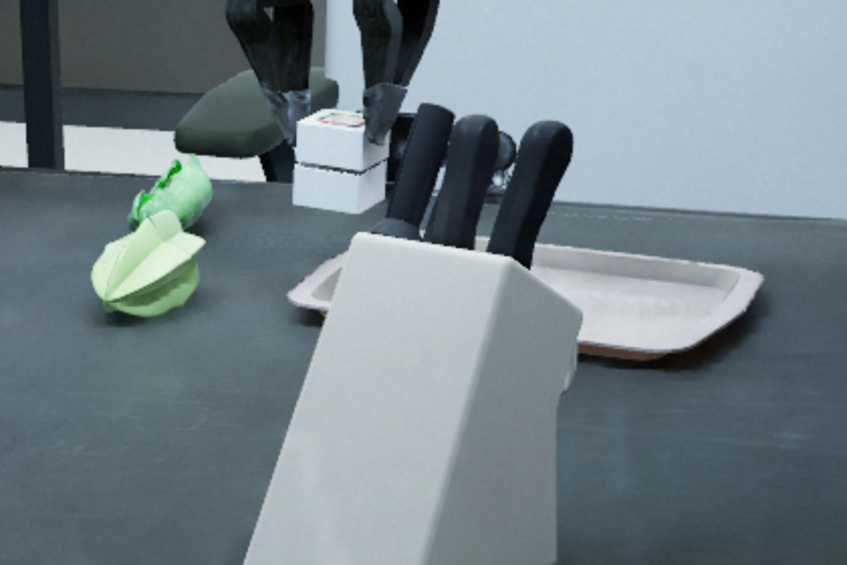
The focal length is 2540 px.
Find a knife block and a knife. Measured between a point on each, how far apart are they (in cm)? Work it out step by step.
Knife block: at (422, 533), depth ≈ 90.3 cm
Knife: at (523, 220), depth ≈ 92.7 cm
Difference in the image plane ≈ 11.9 cm
Depth difference = 92.7 − 90.3 = 2.4 cm
Total distance = √(difference in the image plane² + depth difference²) = √(11.9² + 2.4²) = 12.1 cm
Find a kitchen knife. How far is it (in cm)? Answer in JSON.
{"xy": [460, 212], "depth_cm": 94.5}
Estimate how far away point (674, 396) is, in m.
1.183
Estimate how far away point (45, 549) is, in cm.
101.9
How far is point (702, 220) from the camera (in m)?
1.469
